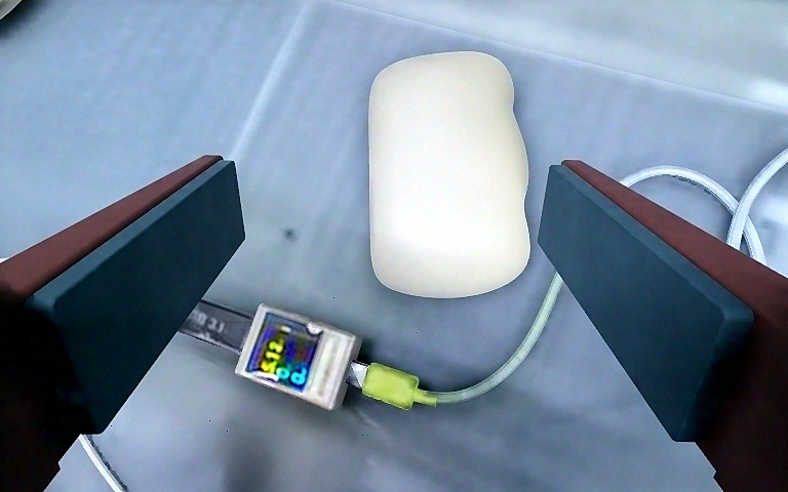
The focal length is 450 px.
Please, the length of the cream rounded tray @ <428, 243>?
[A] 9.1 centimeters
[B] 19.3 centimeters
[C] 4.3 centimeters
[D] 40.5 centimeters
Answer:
A
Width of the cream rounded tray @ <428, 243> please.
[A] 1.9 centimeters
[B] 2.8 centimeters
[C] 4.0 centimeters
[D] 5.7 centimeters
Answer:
D
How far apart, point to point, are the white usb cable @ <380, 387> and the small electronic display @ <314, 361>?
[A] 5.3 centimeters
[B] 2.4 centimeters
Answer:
B
